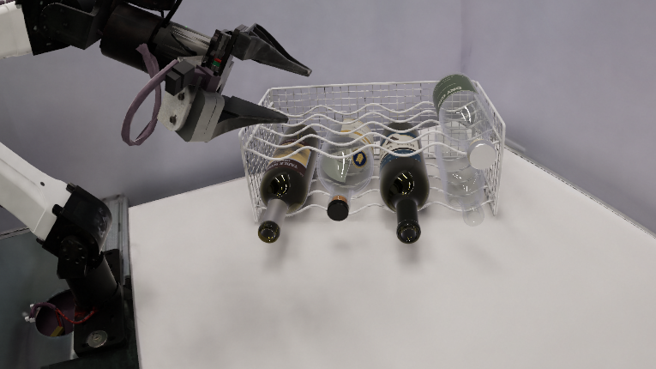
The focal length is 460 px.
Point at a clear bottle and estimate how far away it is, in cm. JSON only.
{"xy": [454, 101], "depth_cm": 61.4}
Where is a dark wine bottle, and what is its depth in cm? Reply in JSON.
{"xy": [279, 184], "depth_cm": 65.2}
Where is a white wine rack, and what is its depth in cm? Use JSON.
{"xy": [242, 148], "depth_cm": 63.7}
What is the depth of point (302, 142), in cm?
75.8
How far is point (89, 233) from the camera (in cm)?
45.9
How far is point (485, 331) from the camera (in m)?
0.47
